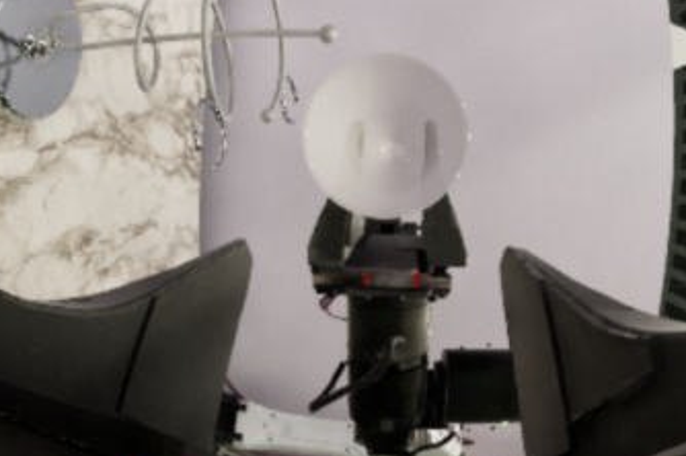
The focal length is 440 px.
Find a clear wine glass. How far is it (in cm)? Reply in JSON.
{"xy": [413, 140], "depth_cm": 24.1}
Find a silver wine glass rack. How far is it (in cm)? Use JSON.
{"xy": [27, 7], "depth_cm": 25.8}
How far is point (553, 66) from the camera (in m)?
0.781
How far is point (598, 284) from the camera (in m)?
0.826
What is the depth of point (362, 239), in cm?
36.5
